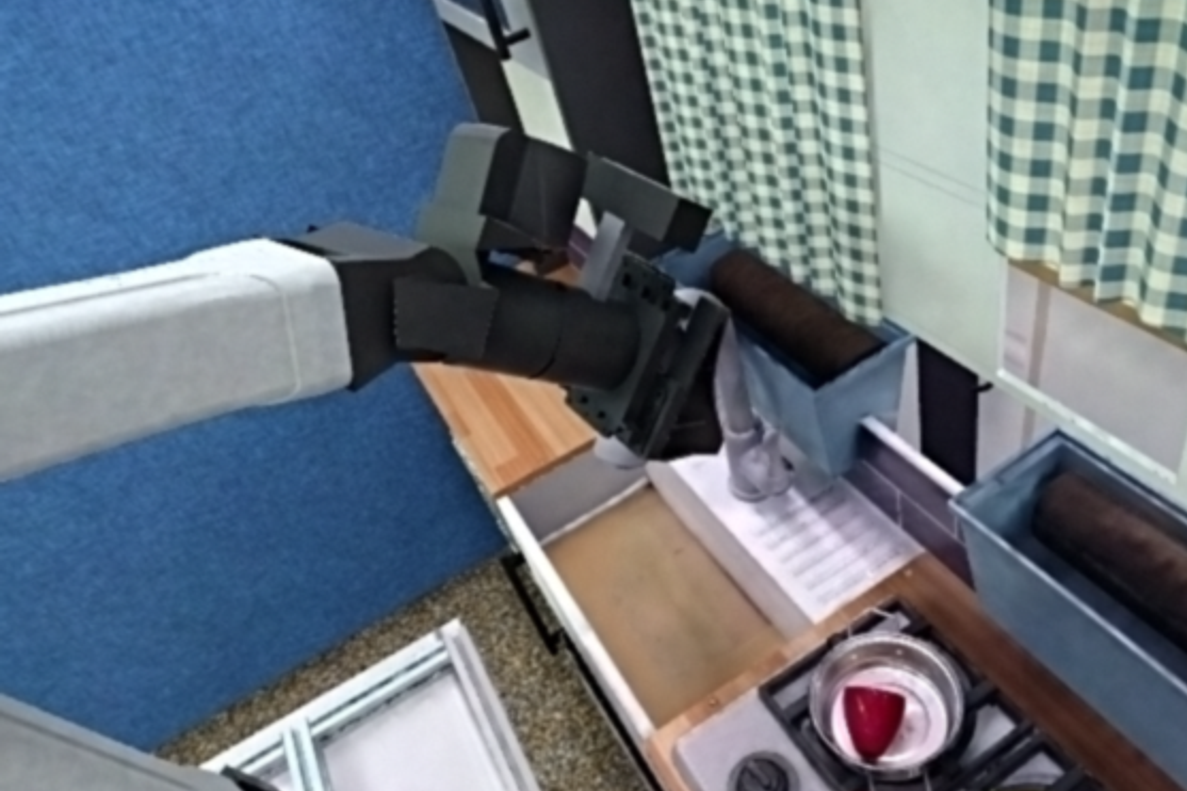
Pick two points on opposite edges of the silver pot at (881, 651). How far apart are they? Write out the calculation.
Physical span ≈ 9.6 cm
Opposite edges: (839, 643), (935, 763)
Span in the image = √((935 − 839)² + (763 − 643)²) = 154 px
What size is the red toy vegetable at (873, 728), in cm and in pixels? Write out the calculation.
Physical span ≈ 4.4 cm
Opposite edges: (873, 688), (873, 759)
Span in the image = 759 − 688 = 71 px
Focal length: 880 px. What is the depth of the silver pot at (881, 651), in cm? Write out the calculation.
Distance from the camera = focal length × physical span ÷ span in the image = 880 × 9.6 ÷ 154 = 54.9 cm
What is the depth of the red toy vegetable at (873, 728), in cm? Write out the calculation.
Distance from the camera = focal length × physical span ÷ span in the image = 880 × 4.4 ÷ 71 = 54.5 cm
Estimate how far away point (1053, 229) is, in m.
0.420
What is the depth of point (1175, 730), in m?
0.471
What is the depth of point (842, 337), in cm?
70.3
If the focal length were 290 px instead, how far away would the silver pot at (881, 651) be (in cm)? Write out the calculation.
Distance from the camera = focal length × physical span ÷ span in the image = 290 × 9.6 ÷ 154 = 18.1 cm
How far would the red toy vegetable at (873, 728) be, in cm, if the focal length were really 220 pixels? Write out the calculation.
Distance from the camera = focal length × physical span ÷ span in the image = 220 × 4.4 ÷ 71 = 13.6 cm
